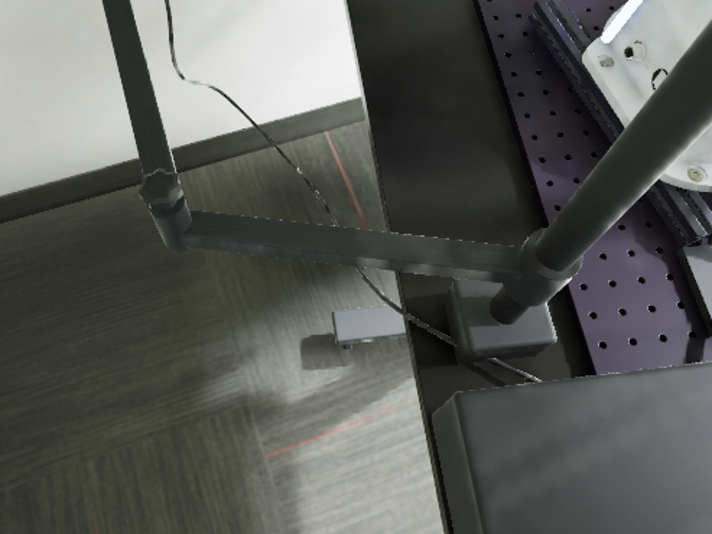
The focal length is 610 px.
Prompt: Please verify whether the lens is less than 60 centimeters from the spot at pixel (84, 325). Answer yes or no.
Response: no

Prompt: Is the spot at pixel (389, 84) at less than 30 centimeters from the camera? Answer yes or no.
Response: no

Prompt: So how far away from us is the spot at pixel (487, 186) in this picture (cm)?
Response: about 58.0 centimeters

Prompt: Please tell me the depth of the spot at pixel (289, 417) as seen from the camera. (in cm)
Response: about 132.0 centimeters

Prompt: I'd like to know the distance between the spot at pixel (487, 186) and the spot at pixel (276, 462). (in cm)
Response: about 89.9 centimeters

